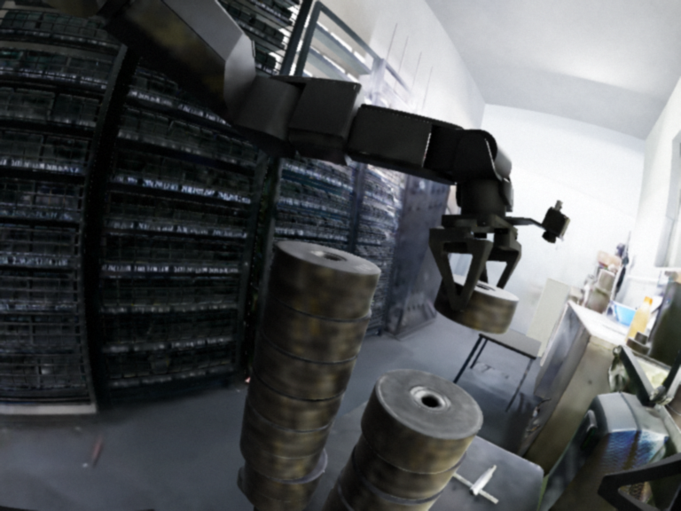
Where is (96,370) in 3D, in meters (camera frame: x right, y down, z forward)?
(-0.878, 0.413, 0.770)

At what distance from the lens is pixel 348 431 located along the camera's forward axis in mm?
475

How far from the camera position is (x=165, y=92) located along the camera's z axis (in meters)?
0.823

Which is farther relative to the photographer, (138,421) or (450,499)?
(138,421)

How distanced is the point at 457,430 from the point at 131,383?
117.9 cm

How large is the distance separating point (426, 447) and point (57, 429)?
121.8cm

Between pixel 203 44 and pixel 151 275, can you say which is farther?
pixel 151 275

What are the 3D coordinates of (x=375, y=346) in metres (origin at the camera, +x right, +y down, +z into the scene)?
(0.258, 0.669, 2.131)

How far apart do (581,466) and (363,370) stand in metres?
1.605

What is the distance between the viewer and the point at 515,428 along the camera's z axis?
53.51 inches

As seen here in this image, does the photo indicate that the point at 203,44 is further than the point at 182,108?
No

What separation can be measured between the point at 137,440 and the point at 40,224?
810mm

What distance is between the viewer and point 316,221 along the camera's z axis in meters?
1.522

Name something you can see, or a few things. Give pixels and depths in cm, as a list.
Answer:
- dark wheel (293, 341): 23.0 cm
- grey wheel (494, 308): 27.9 cm

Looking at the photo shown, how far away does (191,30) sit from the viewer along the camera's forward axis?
0.196 meters

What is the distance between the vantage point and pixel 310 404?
0.238 m

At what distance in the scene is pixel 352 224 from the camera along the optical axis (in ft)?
5.746

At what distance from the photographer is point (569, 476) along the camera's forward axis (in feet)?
0.756
